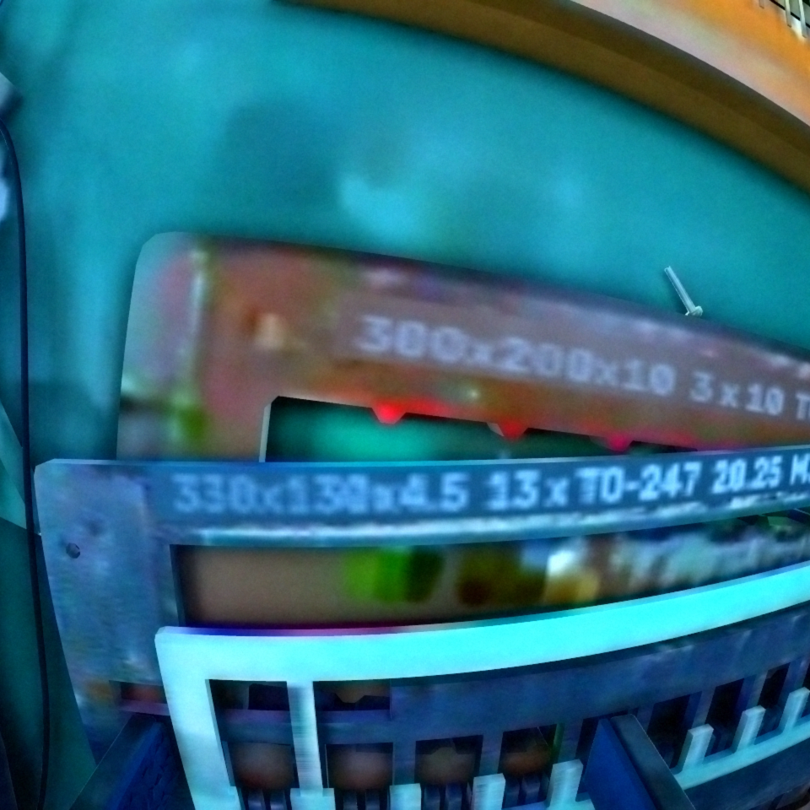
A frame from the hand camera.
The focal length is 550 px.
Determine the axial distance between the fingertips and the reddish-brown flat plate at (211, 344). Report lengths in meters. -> About 0.011 meters, forward only.
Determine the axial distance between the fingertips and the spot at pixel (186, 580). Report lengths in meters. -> About 0.008 meters, forward only.
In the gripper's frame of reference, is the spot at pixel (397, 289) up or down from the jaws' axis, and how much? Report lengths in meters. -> You'd move 0.099 meters up.
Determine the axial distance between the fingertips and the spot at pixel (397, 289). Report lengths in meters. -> About 0.014 meters, forward only.
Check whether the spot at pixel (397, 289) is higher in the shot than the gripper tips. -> Yes.
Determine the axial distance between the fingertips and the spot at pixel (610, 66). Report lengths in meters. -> About 0.021 meters, forward only.
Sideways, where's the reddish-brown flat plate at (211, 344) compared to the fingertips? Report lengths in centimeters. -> Just about 3.2 centimeters left.
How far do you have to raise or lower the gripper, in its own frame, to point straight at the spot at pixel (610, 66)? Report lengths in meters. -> Shift 0.154 meters up.
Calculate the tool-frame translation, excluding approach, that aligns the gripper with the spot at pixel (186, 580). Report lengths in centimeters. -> It's 4.0 centimeters left and 4.2 centimeters up.
